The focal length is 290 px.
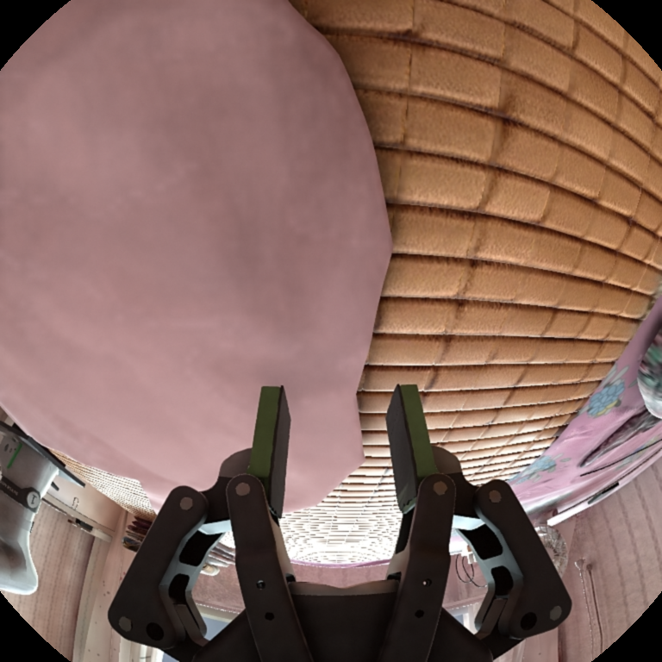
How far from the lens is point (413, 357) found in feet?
0.50

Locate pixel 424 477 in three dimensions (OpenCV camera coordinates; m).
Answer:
(0.030, 0.047, 0.081)

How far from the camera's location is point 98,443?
0.24 meters

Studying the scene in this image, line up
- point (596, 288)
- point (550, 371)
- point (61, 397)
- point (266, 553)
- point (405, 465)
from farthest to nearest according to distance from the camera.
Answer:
point (61, 397)
point (550, 371)
point (596, 288)
point (405, 465)
point (266, 553)

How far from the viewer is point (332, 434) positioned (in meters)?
0.17

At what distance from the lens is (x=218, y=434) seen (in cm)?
18.8

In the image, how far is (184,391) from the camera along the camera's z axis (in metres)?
0.16

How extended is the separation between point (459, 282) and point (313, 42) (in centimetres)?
11.3

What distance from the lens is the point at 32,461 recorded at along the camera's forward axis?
14.05 inches

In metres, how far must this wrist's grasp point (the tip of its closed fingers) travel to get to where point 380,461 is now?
0.14

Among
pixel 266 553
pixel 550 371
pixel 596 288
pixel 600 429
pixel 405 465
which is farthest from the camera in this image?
pixel 600 429

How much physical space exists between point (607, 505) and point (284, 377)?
1636mm

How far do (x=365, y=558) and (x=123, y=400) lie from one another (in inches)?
34.25

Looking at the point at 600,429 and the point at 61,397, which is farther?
the point at 600,429

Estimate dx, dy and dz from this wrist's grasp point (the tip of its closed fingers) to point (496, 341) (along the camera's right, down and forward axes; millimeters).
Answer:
(92, -23, 30)

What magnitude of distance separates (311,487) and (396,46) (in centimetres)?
29.2

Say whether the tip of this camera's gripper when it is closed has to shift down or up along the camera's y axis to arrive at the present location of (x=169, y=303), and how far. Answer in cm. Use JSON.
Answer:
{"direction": "up", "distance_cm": 4.1}

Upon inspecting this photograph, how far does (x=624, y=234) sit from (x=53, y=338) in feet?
1.22

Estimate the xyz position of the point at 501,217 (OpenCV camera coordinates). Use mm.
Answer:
(74, -50, 105)

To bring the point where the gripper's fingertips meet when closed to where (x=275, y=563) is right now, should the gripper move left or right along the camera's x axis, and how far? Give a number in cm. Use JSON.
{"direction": "left", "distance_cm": 1.7}

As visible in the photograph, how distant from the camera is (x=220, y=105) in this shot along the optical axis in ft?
0.22

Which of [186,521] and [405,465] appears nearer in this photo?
[186,521]

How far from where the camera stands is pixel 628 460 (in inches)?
14.65

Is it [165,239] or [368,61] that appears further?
[165,239]

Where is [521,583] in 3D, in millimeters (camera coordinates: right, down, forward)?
(56, 74, 48)

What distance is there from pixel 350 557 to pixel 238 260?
2.988 feet

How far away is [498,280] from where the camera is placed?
0.403 feet
